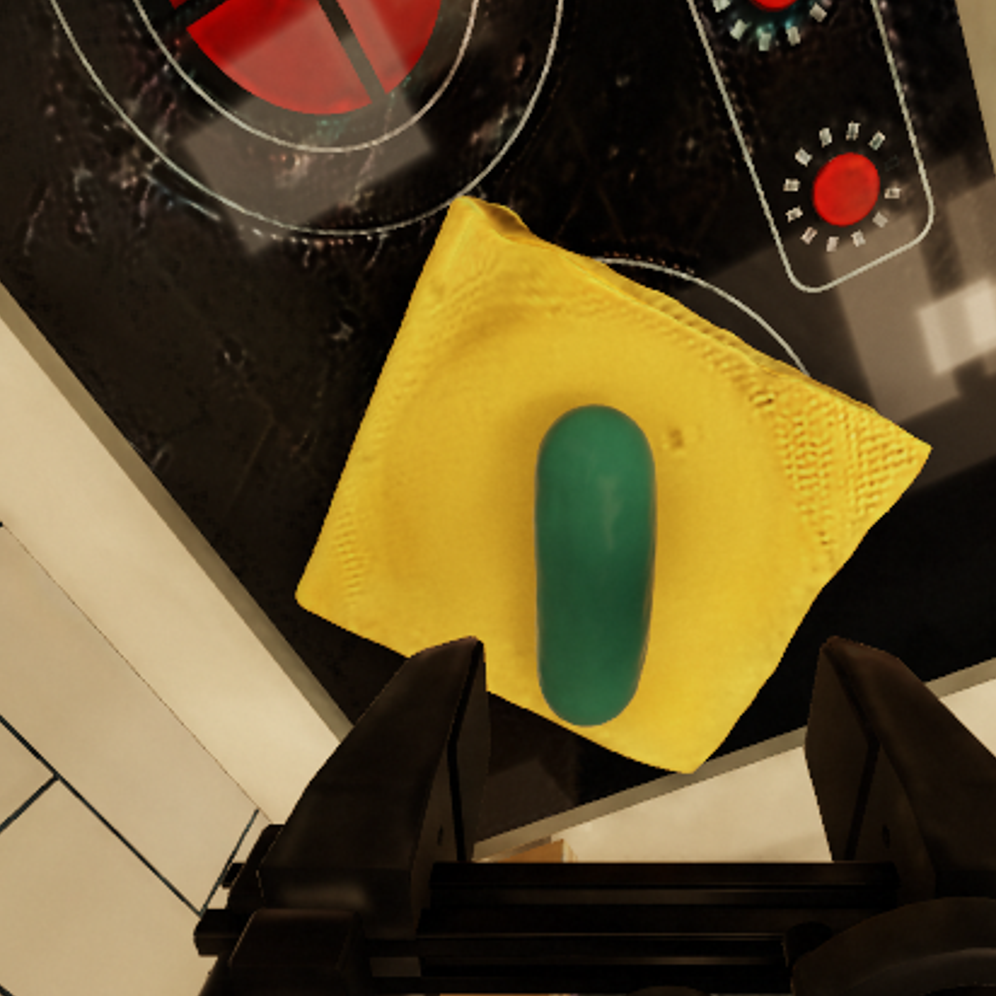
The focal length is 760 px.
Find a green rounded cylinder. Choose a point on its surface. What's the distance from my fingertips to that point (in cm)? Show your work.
Where the fingertips would meet: at (645, 693), depth ~ 12.8 cm
Green rounded cylinder: at (598, 549), depth ~ 14.1 cm
Ahead = object depth - fingertip depth = 14.1 - 12.8 = 1.3 cm
Right of the fingertips ~ -0.8 cm
Down from the fingertips ~ -2.4 cm
Total distance = sqrt(ahead**2 + right**2 + down**2) = sqrt(1.3**2 + (-0.8)**2 + (-2.4)**2) = 2.8 cm
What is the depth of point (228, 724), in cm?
20.5
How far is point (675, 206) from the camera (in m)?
0.144
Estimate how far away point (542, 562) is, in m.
0.147
